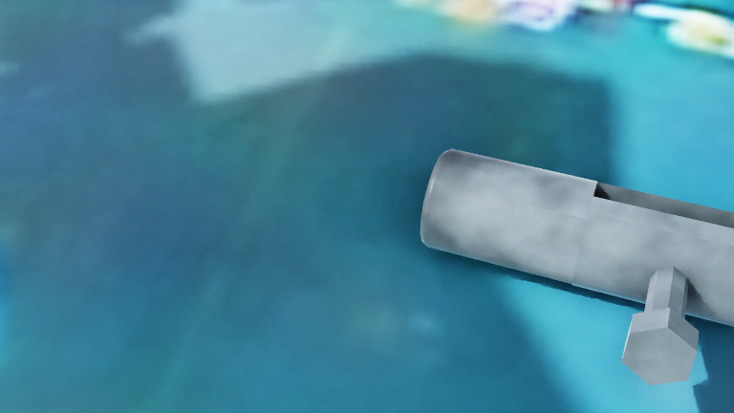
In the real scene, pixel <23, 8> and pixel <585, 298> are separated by 18 cm, point to point.
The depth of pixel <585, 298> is 19 cm.
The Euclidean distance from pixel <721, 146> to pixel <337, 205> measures 9 cm.
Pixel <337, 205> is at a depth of 21 cm.
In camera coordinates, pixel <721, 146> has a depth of 21 cm.
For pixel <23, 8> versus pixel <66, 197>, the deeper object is pixel <23, 8>.
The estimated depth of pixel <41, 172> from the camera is 22 cm.
